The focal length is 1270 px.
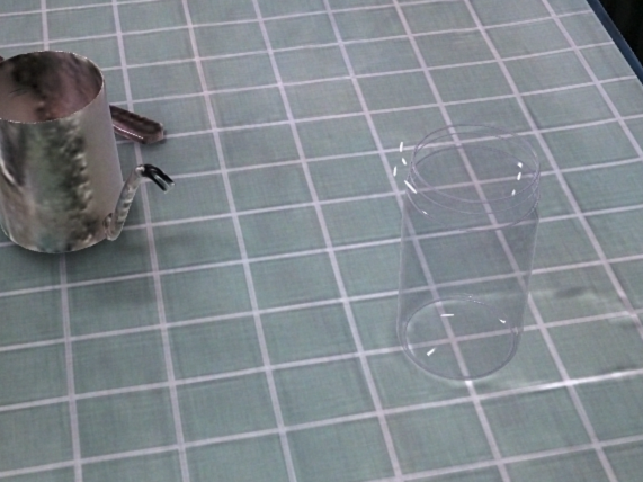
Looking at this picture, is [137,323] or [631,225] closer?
[137,323]

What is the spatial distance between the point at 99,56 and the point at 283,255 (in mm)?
225

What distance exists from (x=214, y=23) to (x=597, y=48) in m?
0.253

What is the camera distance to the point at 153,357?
0.624 meters

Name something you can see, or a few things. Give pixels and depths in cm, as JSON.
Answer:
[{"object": "silver metal container", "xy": [41, 151], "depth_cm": 63.5}, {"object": "clear cylindrical container", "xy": [481, 308], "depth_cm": 57.3}]

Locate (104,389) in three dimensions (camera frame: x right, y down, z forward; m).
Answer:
(-0.104, 0.071, 0.609)

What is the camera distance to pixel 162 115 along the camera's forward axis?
0.772m

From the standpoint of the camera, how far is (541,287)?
65.9 centimetres

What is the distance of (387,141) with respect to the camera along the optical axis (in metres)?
0.752

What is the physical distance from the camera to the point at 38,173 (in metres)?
0.644

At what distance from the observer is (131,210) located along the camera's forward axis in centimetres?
70.7

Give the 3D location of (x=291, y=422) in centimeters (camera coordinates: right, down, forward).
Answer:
(-1.4, 8.5, 59.3)

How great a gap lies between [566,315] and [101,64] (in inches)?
13.71

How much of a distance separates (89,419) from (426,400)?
0.158 meters

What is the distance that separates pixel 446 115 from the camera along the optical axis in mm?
771

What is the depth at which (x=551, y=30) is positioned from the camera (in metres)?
0.840

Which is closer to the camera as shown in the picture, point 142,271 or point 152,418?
point 152,418

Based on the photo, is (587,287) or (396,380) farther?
(587,287)
